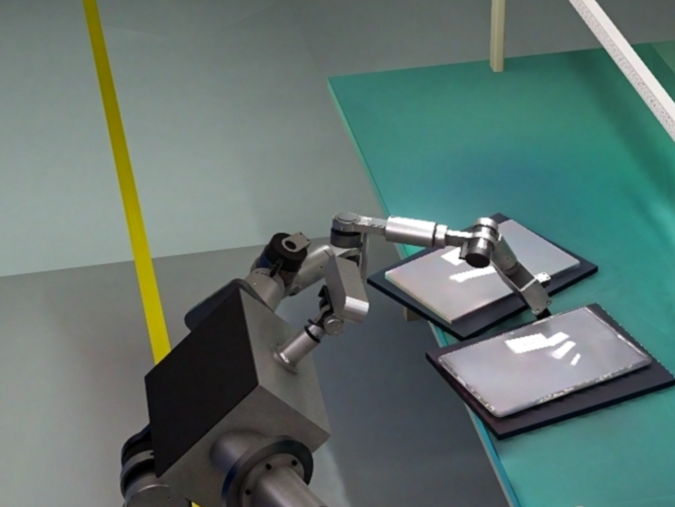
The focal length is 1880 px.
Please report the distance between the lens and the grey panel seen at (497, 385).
3.74 metres

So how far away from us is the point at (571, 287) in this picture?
4.10 metres

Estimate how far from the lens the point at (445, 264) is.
4.13 metres

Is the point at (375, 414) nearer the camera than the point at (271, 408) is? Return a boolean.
false

